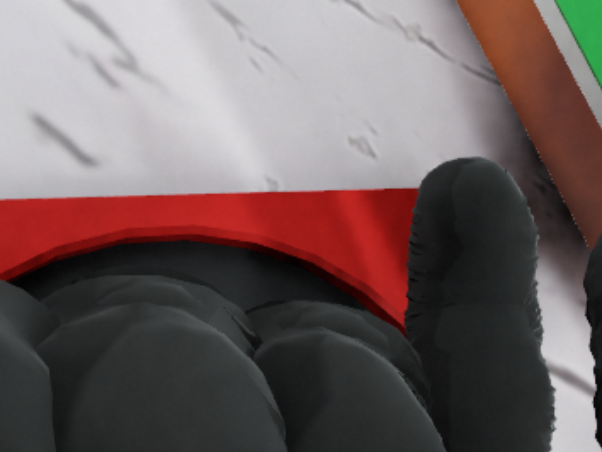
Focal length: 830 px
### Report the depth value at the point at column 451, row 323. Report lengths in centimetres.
12.9

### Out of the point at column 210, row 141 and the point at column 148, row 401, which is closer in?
point at column 148, row 401

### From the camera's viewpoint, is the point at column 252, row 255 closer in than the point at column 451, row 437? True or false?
false

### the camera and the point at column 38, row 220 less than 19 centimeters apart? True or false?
true

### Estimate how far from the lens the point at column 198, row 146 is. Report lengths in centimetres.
17.2

